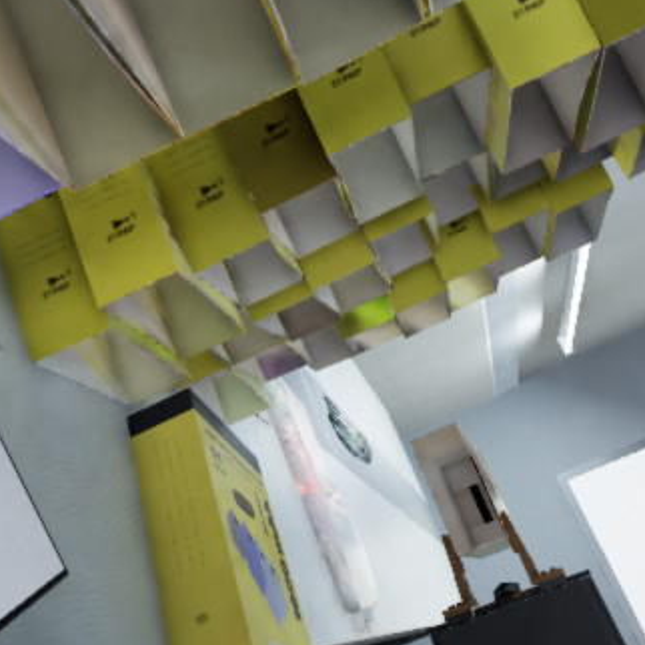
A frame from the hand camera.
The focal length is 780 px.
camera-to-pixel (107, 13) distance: 10 inches.
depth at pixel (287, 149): 16 inches.
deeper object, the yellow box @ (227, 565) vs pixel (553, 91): Pixel (553, 91).
